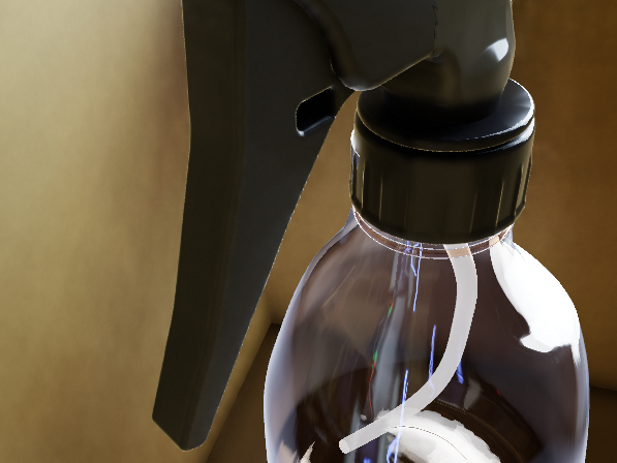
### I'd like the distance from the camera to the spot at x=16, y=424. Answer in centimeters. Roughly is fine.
11

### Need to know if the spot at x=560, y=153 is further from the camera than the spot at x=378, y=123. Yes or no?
Yes

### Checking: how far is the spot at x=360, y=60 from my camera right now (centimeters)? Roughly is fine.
7

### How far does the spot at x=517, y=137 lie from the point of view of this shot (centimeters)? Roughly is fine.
10

